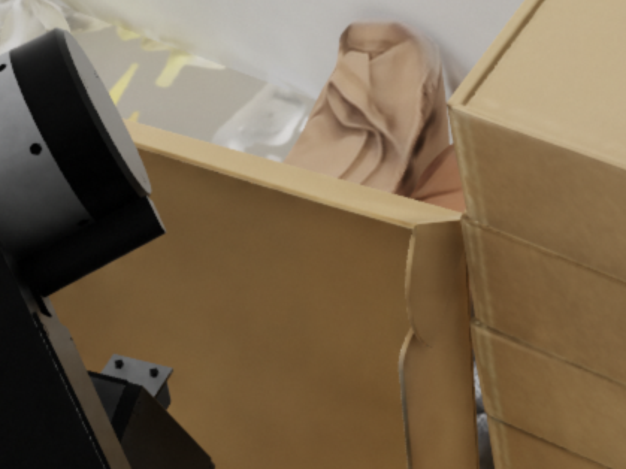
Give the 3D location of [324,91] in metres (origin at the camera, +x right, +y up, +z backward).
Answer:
(0.009, 0.105, -1.555)

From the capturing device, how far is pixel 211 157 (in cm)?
105.6

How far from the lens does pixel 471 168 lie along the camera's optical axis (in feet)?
3.23

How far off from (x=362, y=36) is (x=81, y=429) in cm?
94.3

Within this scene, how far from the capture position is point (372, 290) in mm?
1133

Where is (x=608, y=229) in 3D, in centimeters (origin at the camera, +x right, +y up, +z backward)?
(13.6, 0.2, -95.8)

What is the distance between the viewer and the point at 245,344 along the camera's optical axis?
121.9cm

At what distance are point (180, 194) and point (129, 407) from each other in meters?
0.40

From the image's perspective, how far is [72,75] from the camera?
24.36 inches

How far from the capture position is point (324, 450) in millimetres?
1252

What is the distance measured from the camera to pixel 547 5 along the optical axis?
38.72 inches

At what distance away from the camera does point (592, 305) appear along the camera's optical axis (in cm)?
101.1

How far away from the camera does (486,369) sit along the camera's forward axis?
1113mm

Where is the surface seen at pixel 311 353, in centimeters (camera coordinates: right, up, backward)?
(-0.1, -6.7, -119.6)

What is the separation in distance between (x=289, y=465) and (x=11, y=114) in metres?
0.69
